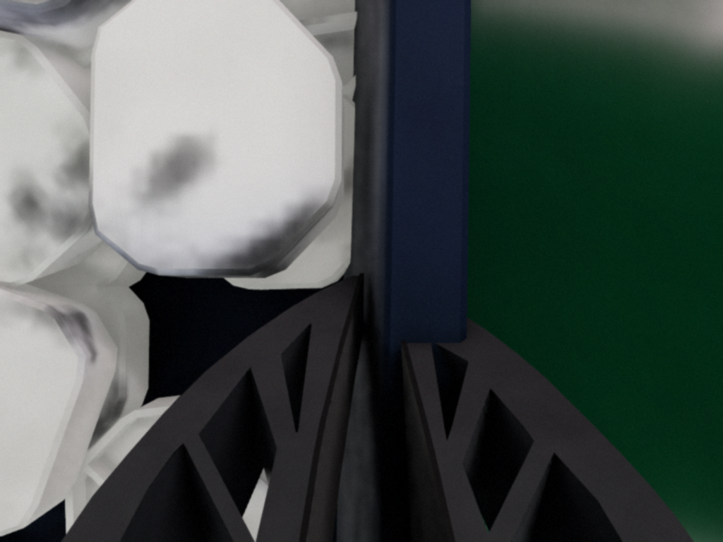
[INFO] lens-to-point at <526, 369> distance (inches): 3.2
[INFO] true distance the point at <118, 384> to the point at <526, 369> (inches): 3.5
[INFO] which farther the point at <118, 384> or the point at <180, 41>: point at <118, 384>
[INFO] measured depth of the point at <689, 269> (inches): 7.5
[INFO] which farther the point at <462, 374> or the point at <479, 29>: point at <479, 29>
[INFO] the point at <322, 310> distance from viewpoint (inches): 3.7
